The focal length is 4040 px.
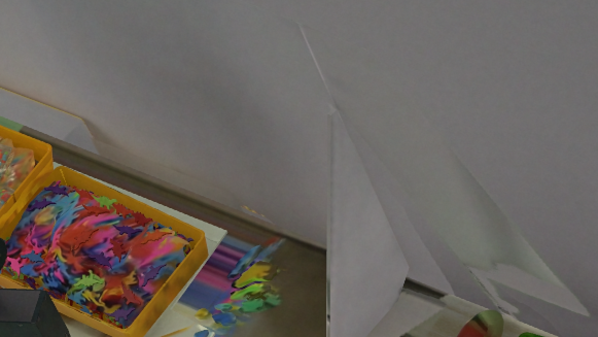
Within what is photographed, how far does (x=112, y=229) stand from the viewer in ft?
14.617

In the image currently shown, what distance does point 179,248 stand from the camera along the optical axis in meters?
4.425

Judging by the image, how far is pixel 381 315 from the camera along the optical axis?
4.335 m

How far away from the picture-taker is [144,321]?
4399mm

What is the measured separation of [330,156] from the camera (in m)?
4.156

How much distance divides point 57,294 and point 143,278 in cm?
10.6

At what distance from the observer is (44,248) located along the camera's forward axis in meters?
4.472

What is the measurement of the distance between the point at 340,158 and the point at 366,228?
0.115 metres

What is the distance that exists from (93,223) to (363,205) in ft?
1.215

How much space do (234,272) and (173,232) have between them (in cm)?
8.0

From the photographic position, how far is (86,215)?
446.7 cm

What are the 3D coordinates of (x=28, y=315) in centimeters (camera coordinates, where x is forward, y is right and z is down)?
(423.0, -28.4, 15.4)

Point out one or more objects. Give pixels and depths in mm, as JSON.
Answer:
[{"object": "partition board", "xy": [360, 277], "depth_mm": 4279}]

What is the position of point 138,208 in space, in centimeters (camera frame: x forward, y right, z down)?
(449.4, -17.9, 4.5)

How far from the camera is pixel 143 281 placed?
14.491 ft
